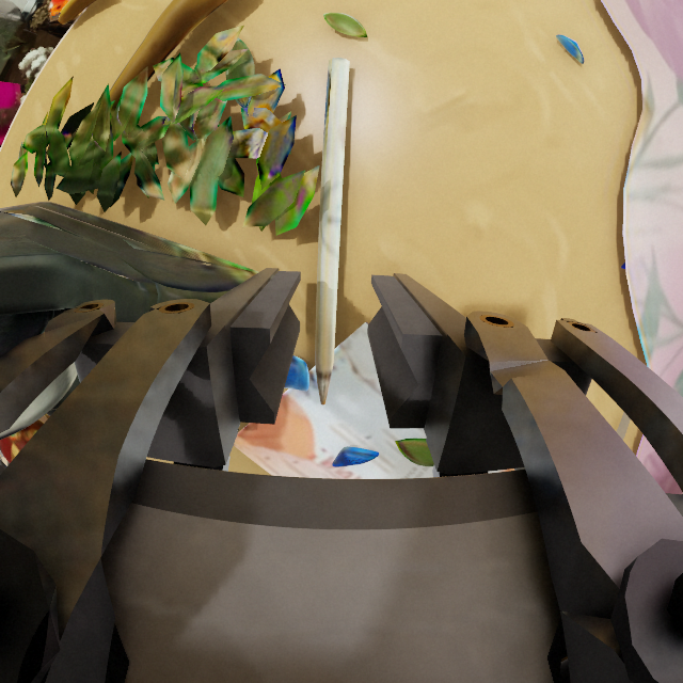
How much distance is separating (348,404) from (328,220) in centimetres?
8.4

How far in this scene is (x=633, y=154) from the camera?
0.272ft

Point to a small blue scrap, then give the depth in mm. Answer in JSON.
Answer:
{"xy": [361, 455], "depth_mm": 156}

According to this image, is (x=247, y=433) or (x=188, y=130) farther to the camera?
(x=247, y=433)

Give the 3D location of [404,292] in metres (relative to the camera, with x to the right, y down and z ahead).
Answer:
(0.017, -0.013, 0.089)

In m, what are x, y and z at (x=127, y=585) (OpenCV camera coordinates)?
(-0.013, 0.015, 0.013)

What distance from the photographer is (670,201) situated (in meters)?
0.084

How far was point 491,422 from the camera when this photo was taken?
0.170ft

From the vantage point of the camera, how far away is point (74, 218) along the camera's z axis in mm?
128

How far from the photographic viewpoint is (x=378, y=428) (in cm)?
15.7

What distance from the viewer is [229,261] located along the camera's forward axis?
139 mm

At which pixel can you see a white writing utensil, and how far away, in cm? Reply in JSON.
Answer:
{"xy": [322, 311], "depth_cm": 13.2}

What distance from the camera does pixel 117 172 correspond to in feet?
0.360

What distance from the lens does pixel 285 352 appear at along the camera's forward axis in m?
0.088

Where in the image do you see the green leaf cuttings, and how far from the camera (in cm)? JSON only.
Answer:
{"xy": [274, 143], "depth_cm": 9.9}

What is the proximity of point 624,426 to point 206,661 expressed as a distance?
0.192 m

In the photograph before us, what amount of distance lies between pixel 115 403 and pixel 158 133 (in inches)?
5.35

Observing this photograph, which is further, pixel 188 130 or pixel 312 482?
pixel 188 130

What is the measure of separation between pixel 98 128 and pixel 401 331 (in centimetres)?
15.0

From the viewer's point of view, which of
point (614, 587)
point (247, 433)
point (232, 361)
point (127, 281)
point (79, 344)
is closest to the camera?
point (614, 587)
